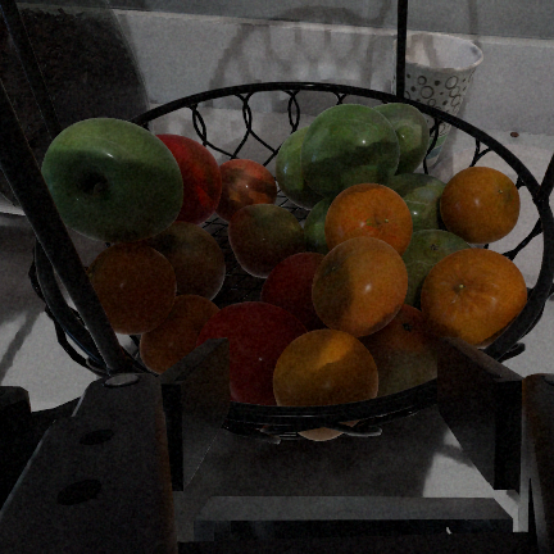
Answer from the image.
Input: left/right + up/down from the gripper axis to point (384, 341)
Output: 28 mm to the right and 13 mm down
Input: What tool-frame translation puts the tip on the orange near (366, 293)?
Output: 17 mm to the right, 15 mm up and 66 mm forward
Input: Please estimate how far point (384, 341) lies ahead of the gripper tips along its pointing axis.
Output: 87 mm
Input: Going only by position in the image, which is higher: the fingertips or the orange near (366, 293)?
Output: the orange near (366, 293)
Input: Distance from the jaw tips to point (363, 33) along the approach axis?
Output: 340 mm
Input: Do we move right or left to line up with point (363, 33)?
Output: right
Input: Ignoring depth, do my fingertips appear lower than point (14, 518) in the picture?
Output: no
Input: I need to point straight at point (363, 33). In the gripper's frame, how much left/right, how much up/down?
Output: 40 mm to the right and 278 mm up
